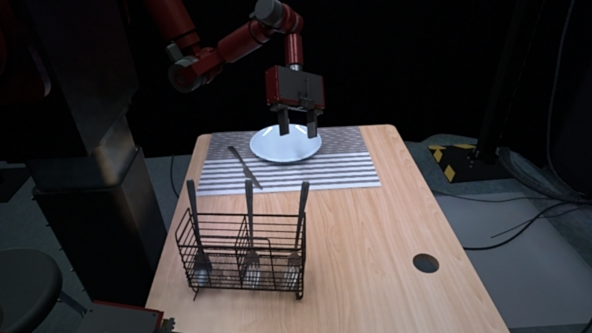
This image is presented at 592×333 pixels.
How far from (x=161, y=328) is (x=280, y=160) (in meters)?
0.634

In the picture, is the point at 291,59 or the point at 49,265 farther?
the point at 49,265

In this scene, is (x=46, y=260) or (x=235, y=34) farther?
(x=46, y=260)

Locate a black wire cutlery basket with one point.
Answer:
(302, 252)

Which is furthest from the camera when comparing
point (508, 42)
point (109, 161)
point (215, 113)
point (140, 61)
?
point (215, 113)

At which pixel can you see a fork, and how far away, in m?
(305,185), 0.639 m

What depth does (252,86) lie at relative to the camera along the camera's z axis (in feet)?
6.844

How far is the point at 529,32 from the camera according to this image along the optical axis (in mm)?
1717

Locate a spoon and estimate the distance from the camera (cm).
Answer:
[192, 203], 66.3 cm

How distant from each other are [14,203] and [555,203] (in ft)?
8.786

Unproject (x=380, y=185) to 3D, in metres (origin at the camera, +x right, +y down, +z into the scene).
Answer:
(0.206, 0.046, 0.922)

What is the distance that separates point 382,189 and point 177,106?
1.507 m

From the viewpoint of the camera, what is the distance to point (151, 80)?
199.8 centimetres

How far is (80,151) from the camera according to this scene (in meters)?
0.592

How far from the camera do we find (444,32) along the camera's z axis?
1.992 m

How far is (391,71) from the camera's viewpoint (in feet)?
6.922

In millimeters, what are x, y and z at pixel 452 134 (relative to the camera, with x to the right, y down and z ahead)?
(979, -199, 2368)

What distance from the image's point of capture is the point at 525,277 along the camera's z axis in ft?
4.788

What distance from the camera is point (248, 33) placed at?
945mm

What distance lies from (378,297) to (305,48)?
159.7 cm

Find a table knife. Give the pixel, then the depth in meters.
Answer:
(251, 176), 0.963 meters
